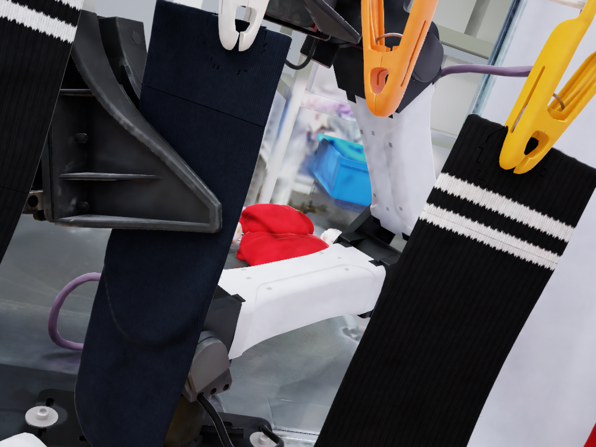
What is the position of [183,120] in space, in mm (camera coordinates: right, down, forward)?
(-52, -47, 289)

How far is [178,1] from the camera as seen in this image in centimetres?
110.3

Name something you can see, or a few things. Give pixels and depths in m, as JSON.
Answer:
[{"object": "black sock", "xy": [501, 215], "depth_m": 0.263}]

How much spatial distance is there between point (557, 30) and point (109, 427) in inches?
11.05

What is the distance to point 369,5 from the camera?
27.0 centimetres

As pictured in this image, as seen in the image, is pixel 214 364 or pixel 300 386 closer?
pixel 214 364

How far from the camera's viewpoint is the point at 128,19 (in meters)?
0.318

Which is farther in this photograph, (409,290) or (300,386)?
(300,386)

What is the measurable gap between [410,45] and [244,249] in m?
0.692

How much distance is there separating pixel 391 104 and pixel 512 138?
0.166 ft

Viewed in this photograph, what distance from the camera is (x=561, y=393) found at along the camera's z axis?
514mm

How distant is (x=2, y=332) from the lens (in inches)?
23.83

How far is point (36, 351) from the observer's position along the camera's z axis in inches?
23.35

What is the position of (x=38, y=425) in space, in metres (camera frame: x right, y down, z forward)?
(-0.198, 0.154, 0.484)

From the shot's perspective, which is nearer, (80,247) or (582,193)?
(582,193)

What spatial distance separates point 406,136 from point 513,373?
23.7 cm

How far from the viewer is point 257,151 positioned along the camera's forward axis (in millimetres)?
277

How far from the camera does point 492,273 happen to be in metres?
0.271
